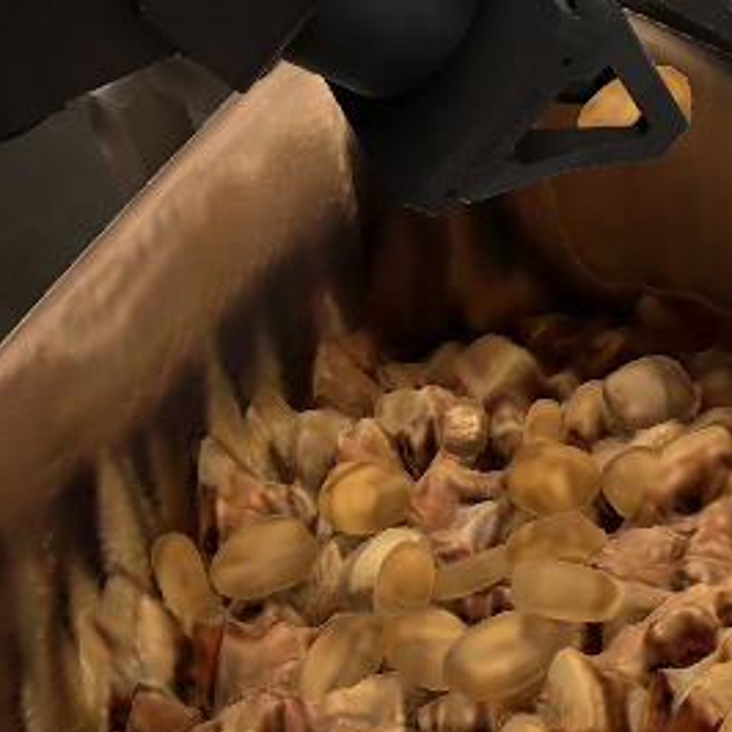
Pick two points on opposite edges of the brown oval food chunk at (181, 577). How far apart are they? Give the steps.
True size ≈ 3.0 cm
Opposite edges: (167, 534), (196, 621)
Apparent size = √((196 - 167)² + (621 - 534)²) = 92 px
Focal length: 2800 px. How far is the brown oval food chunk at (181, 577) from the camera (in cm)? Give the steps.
Distance from the camera = focal length × true size / apparent size = 2800 × 3.0 / 92 = 91.3 cm
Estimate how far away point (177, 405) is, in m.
0.890
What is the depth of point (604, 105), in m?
0.777
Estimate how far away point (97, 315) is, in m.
0.839
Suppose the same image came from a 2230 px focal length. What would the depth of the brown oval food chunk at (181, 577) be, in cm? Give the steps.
Distance from the camera = focal length × true size / apparent size = 2230 × 3.0 / 92 = 72.7 cm
